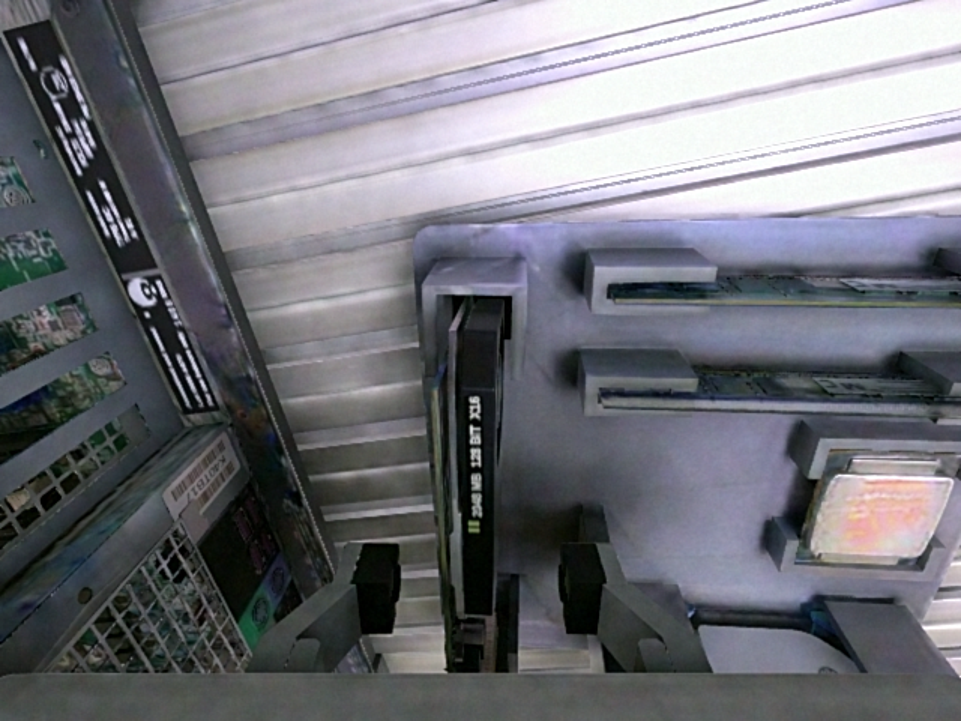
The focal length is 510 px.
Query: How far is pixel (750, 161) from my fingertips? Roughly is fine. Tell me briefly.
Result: 0.16 meters, roughly.
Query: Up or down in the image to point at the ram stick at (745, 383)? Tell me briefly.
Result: Up, in the image.
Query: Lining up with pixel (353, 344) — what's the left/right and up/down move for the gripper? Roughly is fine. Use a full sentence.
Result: Move 0.05 meters to the left and 0.04 meters up to align with pixel (353, 344).
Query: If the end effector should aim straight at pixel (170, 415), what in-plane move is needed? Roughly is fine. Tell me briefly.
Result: Jog 0.12 meters to the left and 0.02 meters up.
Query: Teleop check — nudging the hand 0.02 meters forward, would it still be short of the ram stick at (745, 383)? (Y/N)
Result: Y.
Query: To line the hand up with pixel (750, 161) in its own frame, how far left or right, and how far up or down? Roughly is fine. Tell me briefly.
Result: Shift 0.09 meters to the right and 0.11 meters up.
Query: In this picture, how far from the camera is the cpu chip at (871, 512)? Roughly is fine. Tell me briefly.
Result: The cpu chip at (871, 512) sits about 0.19 meters away.
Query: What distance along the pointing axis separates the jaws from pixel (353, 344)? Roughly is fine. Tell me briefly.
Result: 0.08 meters along the approach axis.
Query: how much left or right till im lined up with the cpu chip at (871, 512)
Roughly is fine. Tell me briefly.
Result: Best guess: 0.15 meters to the right.
